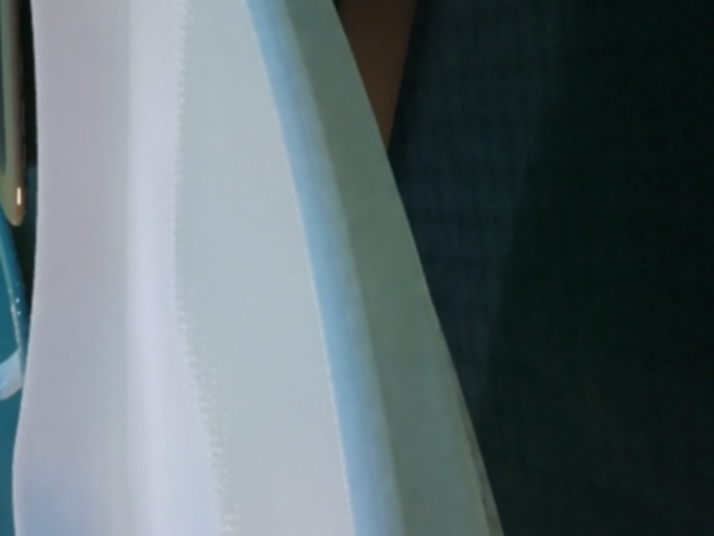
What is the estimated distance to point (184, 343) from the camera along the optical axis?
0.25 m

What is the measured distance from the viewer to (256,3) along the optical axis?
0.12 metres

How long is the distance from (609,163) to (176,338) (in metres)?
0.08

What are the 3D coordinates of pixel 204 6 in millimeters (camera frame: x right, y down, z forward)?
(-19, -33, 210)

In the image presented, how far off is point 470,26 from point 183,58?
0.400 feet

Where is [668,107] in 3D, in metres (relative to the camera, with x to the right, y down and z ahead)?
(0.050, -0.026, 0.263)

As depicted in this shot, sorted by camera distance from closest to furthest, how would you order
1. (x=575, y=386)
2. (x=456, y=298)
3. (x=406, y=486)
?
(x=406, y=486)
(x=575, y=386)
(x=456, y=298)

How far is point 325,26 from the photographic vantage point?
0.425 ft

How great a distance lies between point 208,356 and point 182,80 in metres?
0.04

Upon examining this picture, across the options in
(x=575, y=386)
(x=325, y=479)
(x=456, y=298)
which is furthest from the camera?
(x=456, y=298)

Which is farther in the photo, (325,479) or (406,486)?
(325,479)

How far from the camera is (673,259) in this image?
0.27 metres

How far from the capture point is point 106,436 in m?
0.33

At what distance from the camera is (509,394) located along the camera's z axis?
34.7cm

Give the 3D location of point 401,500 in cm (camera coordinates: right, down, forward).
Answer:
(0.3, 1.3, 9.6)

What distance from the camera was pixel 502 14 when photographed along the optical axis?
0.32 meters

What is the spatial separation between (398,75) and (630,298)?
116 millimetres

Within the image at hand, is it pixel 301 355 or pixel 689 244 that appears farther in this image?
pixel 689 244

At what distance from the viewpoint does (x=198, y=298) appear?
0.24 metres

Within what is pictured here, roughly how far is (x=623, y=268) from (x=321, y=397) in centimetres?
12.6

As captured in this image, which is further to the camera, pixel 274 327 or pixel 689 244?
pixel 689 244

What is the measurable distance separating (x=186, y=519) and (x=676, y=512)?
0.274ft

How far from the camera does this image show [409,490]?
0.318 feet
